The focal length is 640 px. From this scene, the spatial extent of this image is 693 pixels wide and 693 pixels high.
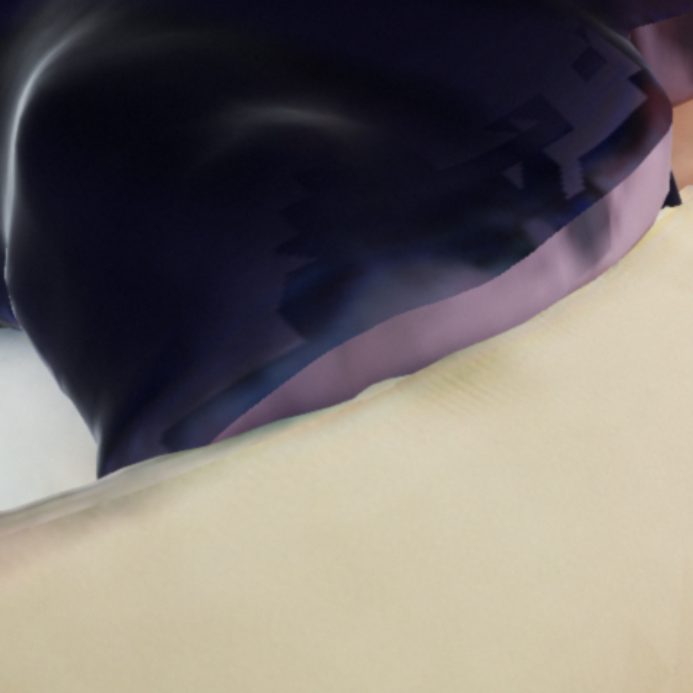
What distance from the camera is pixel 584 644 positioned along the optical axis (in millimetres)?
71

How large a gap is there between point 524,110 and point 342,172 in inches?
1.38

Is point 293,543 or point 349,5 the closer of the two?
point 293,543

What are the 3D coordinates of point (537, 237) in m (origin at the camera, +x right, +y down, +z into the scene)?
(0.028, -0.015, 0.090)

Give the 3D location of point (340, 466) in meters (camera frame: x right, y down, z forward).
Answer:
(-0.001, 0.014, 0.077)

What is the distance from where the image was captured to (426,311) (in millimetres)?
82

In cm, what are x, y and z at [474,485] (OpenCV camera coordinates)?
(1.6, 1.8, 8.0)

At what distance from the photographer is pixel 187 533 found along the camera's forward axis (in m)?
0.07

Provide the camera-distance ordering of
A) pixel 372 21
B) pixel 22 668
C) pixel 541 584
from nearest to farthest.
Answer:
1. pixel 22 668
2. pixel 541 584
3. pixel 372 21

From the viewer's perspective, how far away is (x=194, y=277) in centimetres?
7.7

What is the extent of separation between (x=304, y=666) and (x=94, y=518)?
27mm

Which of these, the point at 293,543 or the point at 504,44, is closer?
the point at 293,543

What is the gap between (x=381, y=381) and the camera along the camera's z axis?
8.6 cm

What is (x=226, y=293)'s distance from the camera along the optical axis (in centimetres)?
7.4

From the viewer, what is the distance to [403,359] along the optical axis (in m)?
0.09

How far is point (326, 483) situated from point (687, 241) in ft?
0.34

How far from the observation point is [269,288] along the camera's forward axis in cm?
7.3

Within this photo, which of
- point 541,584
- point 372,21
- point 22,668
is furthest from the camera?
point 372,21

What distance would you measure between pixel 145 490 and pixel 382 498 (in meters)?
0.03

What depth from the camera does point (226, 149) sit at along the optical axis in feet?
0.26

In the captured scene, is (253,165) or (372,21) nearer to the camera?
(253,165)

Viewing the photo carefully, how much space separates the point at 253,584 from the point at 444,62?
8.1cm
